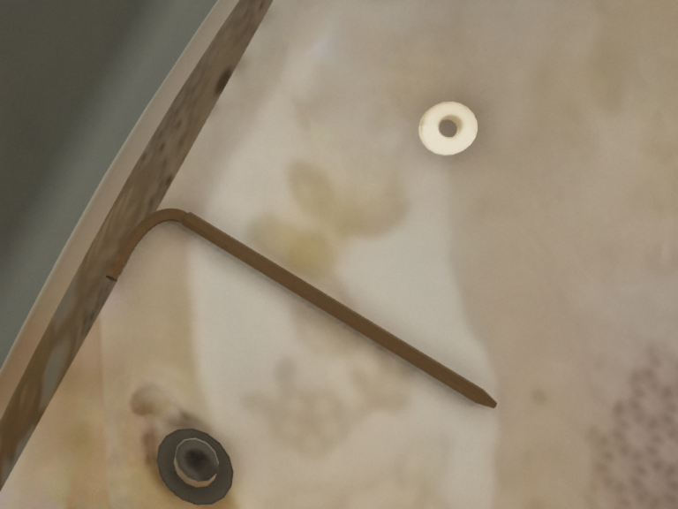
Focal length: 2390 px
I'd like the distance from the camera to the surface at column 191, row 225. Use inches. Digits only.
20.3
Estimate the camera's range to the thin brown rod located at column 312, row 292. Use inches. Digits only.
20.1
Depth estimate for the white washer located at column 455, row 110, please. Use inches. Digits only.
20.7
